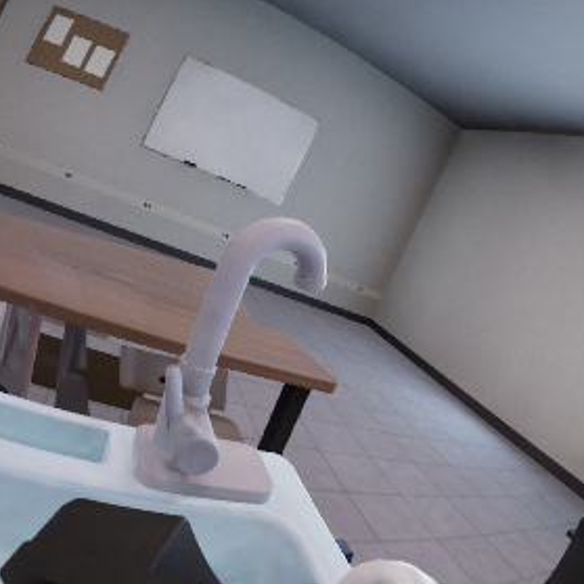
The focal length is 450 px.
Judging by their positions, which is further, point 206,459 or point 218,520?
point 218,520

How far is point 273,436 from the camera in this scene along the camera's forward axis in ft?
3.00

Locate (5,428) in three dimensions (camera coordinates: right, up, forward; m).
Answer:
(-0.186, -0.080, 0.236)

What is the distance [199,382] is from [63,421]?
0.10m

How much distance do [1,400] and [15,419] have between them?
15 mm

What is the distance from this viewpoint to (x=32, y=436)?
0.24 meters

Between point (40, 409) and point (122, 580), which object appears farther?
point (40, 409)

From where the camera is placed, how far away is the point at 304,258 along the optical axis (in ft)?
0.89

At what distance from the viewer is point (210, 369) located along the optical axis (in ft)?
0.81

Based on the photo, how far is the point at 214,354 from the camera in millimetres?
244

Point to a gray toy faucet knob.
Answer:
[185,434]

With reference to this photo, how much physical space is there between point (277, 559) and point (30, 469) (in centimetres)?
15.0

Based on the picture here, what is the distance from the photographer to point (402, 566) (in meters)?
0.12

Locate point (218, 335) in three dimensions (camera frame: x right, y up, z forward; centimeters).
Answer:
(-4.0, -2.3, 24.1)

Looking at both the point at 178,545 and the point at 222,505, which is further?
the point at 222,505

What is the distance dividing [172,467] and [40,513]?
0.08 metres

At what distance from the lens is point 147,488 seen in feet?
0.74

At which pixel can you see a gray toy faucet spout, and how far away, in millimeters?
(195, 371), 241 millimeters

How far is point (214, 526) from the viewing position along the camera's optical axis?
0.774ft
